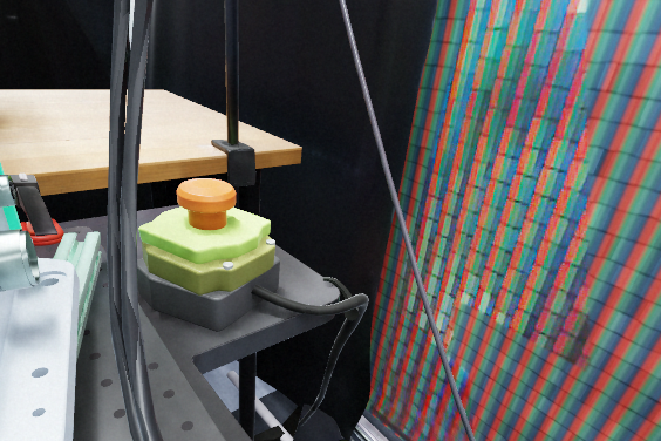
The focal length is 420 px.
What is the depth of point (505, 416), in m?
0.835
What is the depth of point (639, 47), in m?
0.531
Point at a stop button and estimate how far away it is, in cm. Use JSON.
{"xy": [230, 248], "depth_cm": 28.6}
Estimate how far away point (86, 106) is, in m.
0.832
